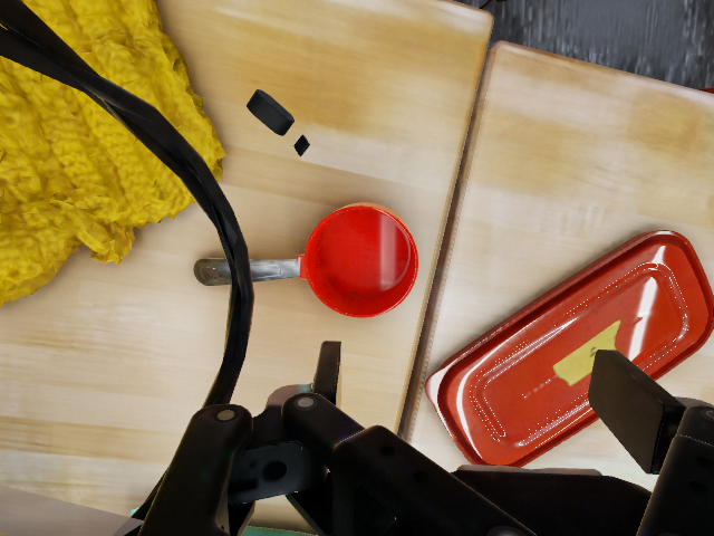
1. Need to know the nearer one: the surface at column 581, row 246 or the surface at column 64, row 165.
the surface at column 64, row 165
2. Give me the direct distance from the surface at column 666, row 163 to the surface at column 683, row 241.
62 mm
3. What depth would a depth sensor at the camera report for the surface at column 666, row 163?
346 mm
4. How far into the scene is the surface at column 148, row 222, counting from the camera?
288 mm
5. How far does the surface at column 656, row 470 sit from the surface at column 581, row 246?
257 mm
